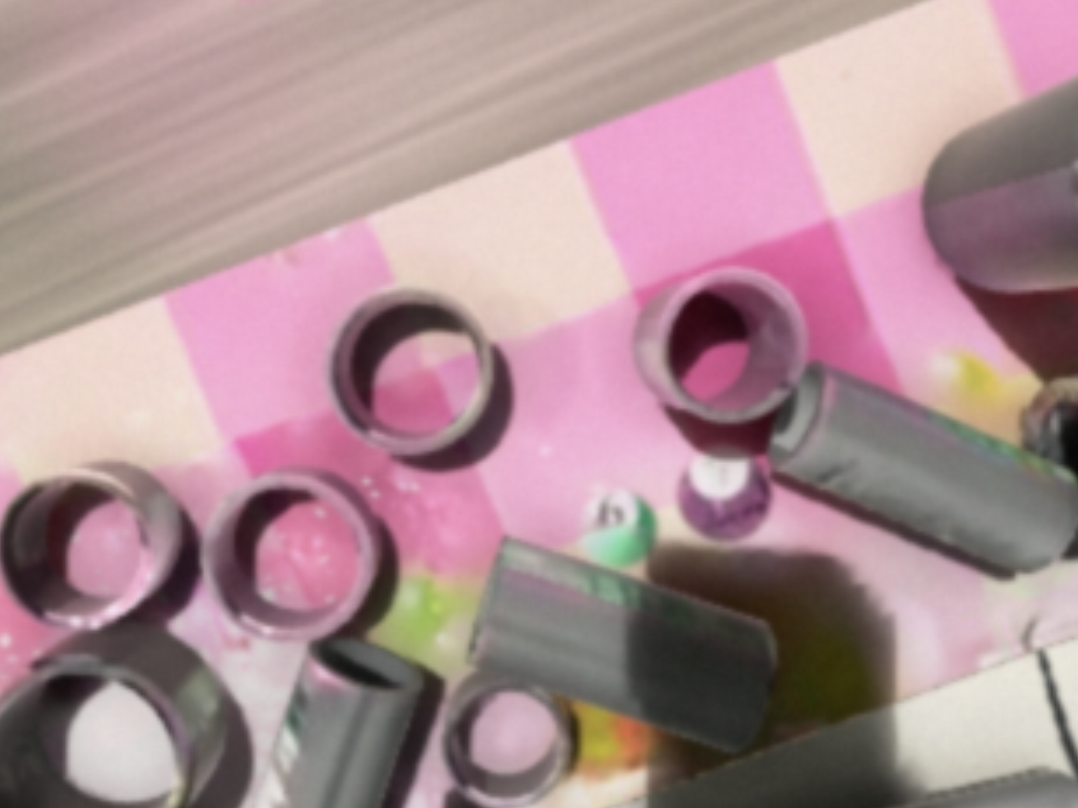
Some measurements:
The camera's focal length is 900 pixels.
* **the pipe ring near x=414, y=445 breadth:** 27mm
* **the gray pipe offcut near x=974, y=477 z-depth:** 139mm
